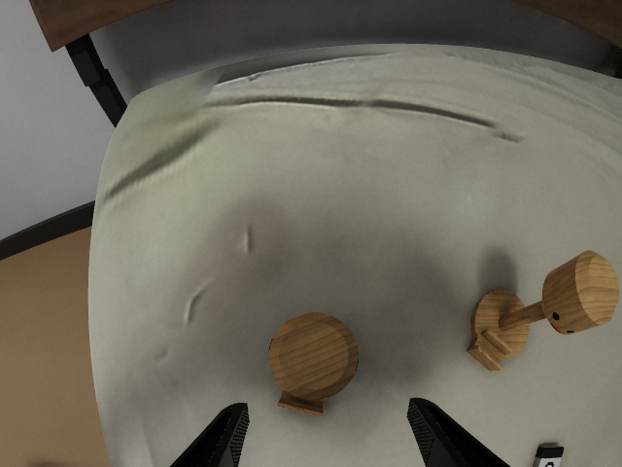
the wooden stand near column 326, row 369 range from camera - 109 millimetres
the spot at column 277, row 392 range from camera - 166 millimetres
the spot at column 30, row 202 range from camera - 518 millimetres
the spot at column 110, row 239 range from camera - 211 millimetres
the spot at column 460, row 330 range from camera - 181 millimetres
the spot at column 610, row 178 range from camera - 250 millimetres
